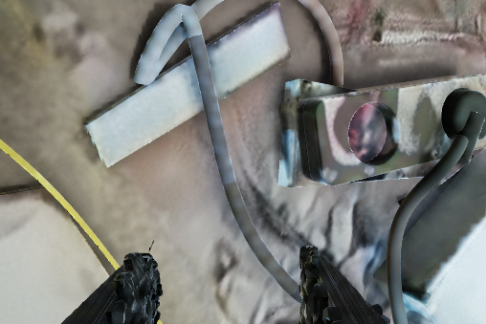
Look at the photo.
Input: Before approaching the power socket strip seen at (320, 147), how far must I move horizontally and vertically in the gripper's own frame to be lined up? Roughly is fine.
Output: right: 0.05 meters / down: 0.06 meters
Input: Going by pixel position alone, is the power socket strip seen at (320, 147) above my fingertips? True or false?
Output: true
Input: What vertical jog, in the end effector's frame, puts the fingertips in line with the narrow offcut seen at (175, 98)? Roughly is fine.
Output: down: 0.03 meters
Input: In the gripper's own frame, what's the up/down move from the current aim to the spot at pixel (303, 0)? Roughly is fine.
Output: up: 0.01 meters
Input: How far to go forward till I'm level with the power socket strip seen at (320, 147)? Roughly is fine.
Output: 0.15 meters
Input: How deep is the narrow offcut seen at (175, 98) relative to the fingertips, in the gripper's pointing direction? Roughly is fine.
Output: 0.16 meters
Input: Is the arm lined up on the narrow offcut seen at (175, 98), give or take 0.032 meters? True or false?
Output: false
